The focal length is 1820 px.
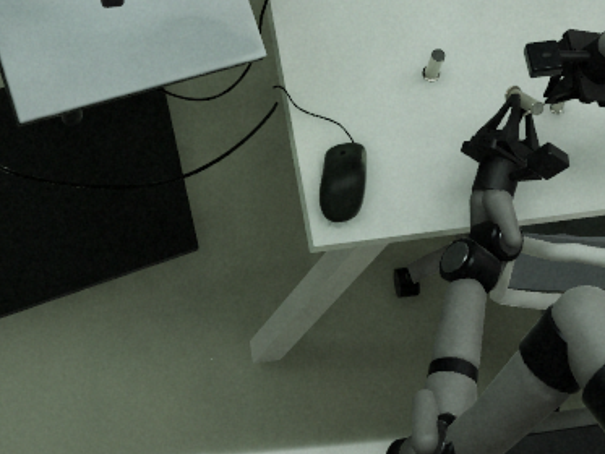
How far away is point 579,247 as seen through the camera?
92.76 inches

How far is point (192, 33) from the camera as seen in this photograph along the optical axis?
7.808 feet

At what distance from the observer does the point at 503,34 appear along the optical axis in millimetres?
2608

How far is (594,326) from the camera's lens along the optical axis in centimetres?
200.5

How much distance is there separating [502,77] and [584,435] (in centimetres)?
70.6

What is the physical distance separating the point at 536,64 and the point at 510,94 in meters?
0.176

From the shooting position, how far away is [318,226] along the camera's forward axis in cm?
248.5

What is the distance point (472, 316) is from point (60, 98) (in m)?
0.596

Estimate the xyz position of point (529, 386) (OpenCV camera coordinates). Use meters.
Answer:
(0.257, 0.181, 2.059)

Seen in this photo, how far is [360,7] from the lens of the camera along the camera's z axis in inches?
102.38

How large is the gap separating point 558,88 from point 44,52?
26.27 inches

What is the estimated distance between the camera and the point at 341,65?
2567 mm

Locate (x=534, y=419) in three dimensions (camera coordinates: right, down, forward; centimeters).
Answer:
(26.6, 22.0, 208.7)

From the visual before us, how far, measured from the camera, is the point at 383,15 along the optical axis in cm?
260.0
